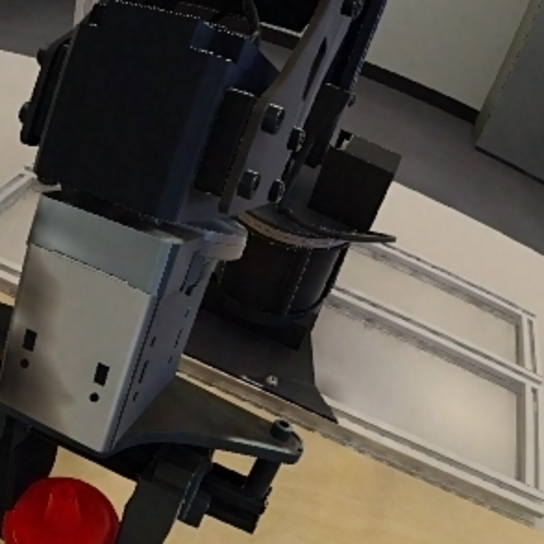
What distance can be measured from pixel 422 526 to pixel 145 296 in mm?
314

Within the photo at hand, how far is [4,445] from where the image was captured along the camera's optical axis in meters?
0.133

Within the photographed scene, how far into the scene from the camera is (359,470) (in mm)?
363

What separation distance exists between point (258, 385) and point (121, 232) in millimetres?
296

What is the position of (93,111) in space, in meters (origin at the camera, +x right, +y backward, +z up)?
(-0.030, -0.094, 0.028)

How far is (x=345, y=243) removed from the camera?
1.213 feet

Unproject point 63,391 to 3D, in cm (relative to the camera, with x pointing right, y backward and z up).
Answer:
(-4.0, -10.4, -2.2)

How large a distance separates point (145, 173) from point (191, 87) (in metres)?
0.016

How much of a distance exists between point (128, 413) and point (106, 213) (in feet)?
0.131

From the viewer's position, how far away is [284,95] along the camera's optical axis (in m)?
0.099

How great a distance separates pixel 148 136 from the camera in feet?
0.303

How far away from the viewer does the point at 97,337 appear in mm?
101

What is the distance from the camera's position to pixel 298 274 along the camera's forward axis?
0.369 meters

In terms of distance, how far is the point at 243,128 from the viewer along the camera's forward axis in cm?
9.3

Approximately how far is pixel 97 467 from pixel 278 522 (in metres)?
0.113

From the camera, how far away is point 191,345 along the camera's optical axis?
391 millimetres

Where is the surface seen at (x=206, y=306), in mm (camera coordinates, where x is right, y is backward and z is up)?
(-48, -419, -25)
